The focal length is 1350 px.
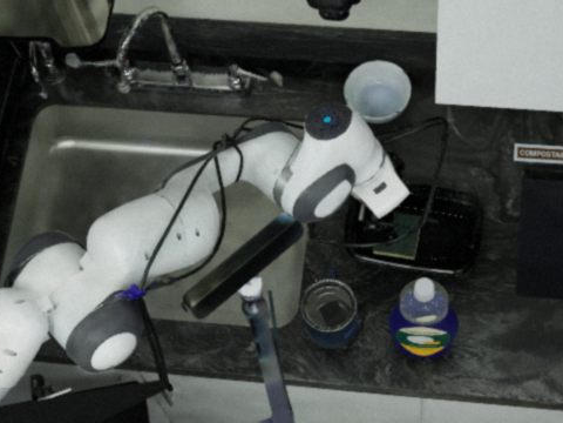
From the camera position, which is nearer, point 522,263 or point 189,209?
point 189,209

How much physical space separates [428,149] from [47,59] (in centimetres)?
70.4

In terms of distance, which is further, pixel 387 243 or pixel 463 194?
pixel 463 194

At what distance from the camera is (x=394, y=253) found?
2278mm

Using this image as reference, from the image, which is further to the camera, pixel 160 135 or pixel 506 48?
pixel 160 135

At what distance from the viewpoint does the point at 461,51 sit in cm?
175.2

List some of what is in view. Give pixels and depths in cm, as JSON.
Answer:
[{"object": "black dish rack", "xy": [1, 72], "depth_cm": 237.8}, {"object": "black container", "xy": [438, 242], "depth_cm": 229.7}, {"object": "dark blue cup", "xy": [348, 330], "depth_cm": 218.1}, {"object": "tap lever", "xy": [69, 59], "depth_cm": 239.7}, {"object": "white bowl", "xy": [373, 80], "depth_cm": 242.1}, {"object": "blue dish soap bottle", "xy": [408, 317], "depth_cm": 204.9}]

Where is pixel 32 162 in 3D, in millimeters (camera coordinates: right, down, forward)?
(-462, -90, 2510)

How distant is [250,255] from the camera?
1.643 m

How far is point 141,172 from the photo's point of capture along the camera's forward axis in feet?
8.428

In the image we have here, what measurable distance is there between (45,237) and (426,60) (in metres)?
0.869

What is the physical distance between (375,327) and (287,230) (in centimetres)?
63.5

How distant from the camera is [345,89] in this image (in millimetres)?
2375

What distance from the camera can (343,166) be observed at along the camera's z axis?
1971 mm

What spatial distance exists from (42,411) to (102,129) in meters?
0.858

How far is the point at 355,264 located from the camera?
90.48 inches

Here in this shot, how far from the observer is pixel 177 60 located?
2.383 meters

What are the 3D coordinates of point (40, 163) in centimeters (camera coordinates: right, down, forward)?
(-45.6, -9.0, 256.2)
